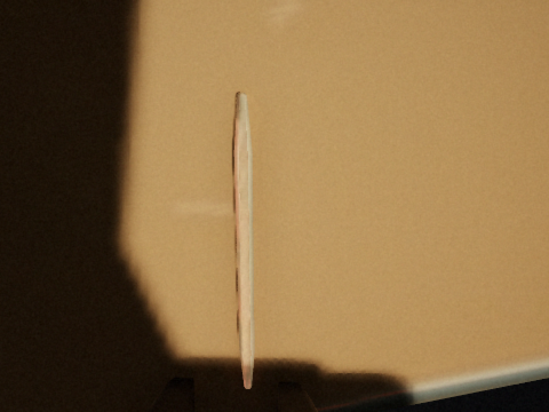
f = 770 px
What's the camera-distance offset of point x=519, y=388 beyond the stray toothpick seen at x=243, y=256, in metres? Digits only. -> 0.220
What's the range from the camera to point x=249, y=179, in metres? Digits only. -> 0.084
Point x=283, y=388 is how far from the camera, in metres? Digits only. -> 0.099
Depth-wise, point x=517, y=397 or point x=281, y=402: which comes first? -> point x=281, y=402
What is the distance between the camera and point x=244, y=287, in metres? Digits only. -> 0.092
